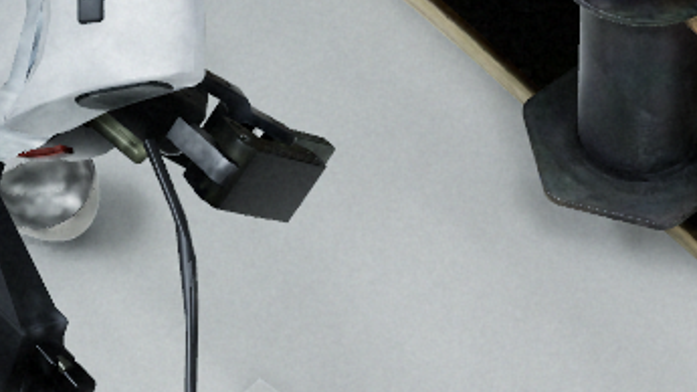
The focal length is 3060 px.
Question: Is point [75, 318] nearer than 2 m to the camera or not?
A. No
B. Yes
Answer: B

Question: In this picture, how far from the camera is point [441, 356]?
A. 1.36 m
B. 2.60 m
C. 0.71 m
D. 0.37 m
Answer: A

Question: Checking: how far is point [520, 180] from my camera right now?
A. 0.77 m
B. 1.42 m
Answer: B

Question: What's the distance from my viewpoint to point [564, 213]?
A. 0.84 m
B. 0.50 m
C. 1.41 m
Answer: C

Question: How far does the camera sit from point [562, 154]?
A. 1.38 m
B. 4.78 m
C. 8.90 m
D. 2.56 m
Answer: A

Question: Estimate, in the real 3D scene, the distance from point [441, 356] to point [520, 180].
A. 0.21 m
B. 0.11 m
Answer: B

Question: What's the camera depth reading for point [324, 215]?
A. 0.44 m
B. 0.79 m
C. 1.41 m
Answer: C

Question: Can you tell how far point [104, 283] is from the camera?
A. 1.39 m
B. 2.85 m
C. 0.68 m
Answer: A

